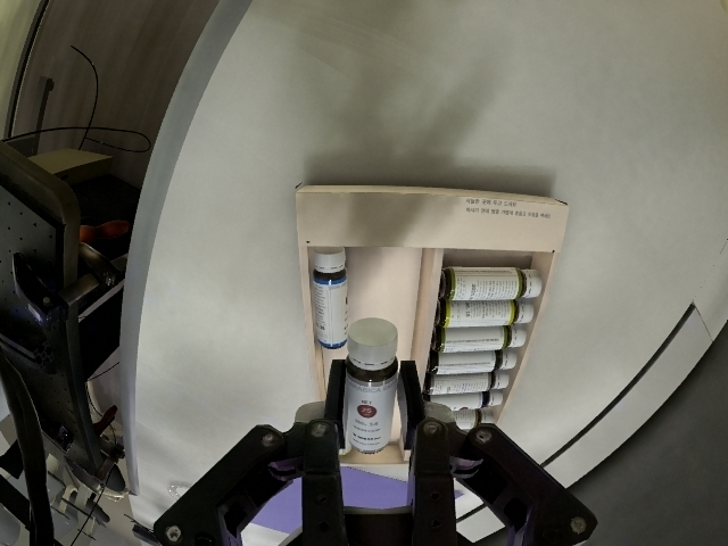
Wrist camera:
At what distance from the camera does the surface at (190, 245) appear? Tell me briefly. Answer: Maybe 23.0cm.
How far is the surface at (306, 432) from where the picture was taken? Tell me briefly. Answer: Roughly 10.0cm.
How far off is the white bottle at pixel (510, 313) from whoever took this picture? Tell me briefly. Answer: It's about 22.4cm away.
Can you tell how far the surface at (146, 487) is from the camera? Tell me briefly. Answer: Depth: 44.3cm.
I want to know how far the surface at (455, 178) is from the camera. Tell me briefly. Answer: The surface at (455, 178) sits about 21.0cm away.
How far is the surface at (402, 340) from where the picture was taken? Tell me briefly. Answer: It's about 26.3cm away.
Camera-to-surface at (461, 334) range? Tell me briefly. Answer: Roughly 23.5cm.
